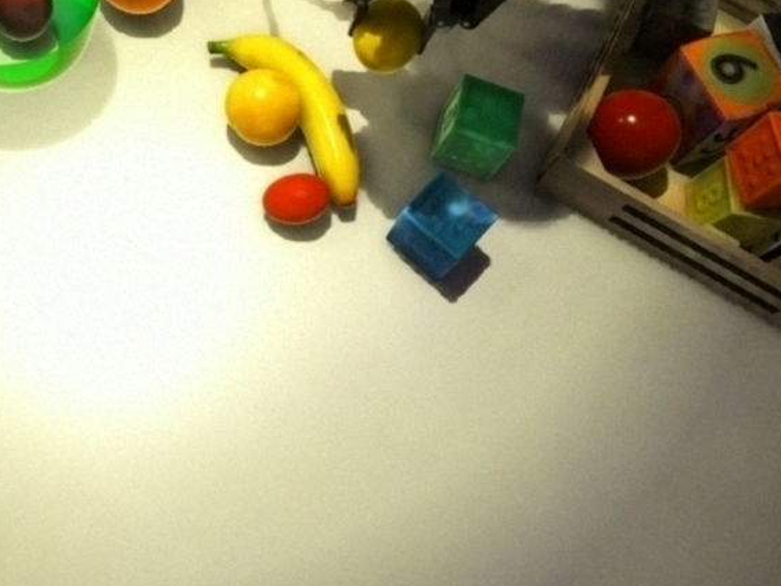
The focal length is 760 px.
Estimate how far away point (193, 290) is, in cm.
57.8
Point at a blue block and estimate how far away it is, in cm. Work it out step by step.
Location: (435, 238)
Opposite edges: (409, 259), (470, 192)
Apparent size = √((470 − 409)² + (259 − 192)²) = 91 px
Real size ≈ 7.1 cm
Depth = focal length × real size ÷ apparent size = 760 × 7.1 ÷ 91 = 59.3 cm
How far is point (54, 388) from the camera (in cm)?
53.9
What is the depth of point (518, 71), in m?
0.694
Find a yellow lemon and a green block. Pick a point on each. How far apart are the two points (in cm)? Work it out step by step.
Yellow lemon: at (388, 46), depth ≈ 58.2 cm
Green block: at (461, 140), depth ≈ 61.1 cm
Difference across the image ≈ 9.2 cm
Depth difference = 61.1 − 58.2 = 2.9 cm
Straight-line distance = √(difference across the image² + depth difference²) = √(9.2² + 2.9²) = 9.6 cm
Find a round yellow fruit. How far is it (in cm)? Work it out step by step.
Location: (269, 115)
Opposite edges: (224, 107), (301, 107)
Apparent size = 301 − 224 = 77 px
Real size ≈ 6.1 cm
Depth = focal length × real size ÷ apparent size = 760 × 6.1 ÷ 77 = 60.2 cm
